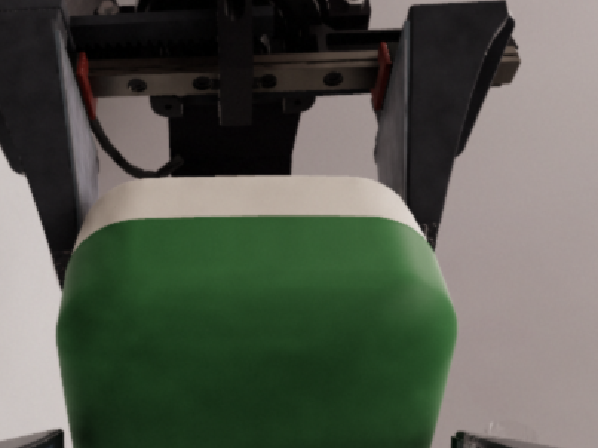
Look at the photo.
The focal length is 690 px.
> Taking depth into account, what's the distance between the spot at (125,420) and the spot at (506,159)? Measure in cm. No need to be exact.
121
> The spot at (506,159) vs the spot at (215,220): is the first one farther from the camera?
yes
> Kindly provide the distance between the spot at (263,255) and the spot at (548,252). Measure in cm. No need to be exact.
97
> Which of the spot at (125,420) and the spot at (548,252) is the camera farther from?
spot at (548,252)
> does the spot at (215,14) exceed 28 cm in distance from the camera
no
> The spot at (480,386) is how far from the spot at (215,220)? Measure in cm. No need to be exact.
80
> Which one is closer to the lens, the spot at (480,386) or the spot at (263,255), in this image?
spot at (263,255)
